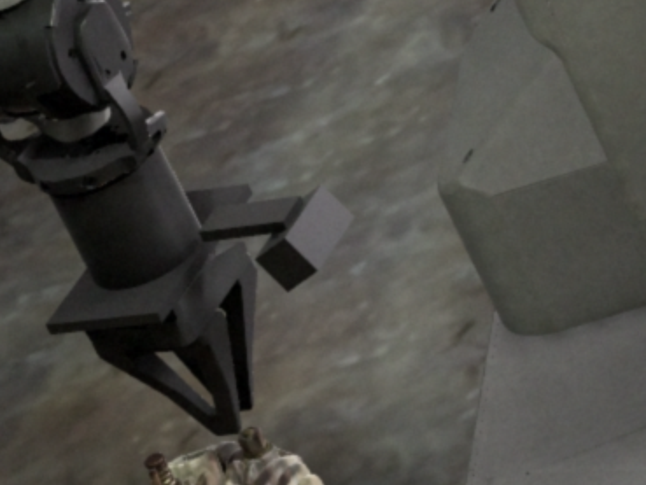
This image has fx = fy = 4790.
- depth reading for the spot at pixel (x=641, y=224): 281 cm
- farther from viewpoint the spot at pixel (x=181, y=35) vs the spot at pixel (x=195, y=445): the spot at pixel (x=181, y=35)
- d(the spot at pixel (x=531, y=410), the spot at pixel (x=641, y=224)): 13 cm
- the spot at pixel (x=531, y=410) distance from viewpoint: 280 cm
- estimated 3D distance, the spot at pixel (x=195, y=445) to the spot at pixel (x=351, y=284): 19 cm
